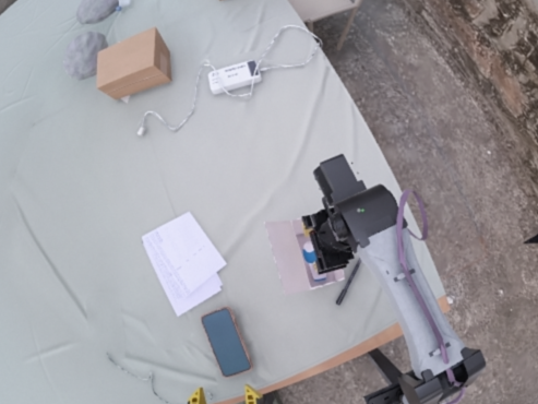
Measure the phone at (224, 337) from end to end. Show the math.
True size ≈ 16.4 cm
Edges: (213, 310), (239, 374)
Apparent size = √((239 − 213)² + (374 − 310)²) = 69 px
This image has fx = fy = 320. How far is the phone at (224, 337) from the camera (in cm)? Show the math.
Depth = focal length × true size / apparent size = 320 × 16.4 / 69 = 76.1 cm
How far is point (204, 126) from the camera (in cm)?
82.3
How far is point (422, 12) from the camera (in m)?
1.18
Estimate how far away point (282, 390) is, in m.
1.27
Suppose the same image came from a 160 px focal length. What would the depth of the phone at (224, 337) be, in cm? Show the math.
Depth = focal length × true size / apparent size = 160 × 16.4 / 69 = 38.0 cm
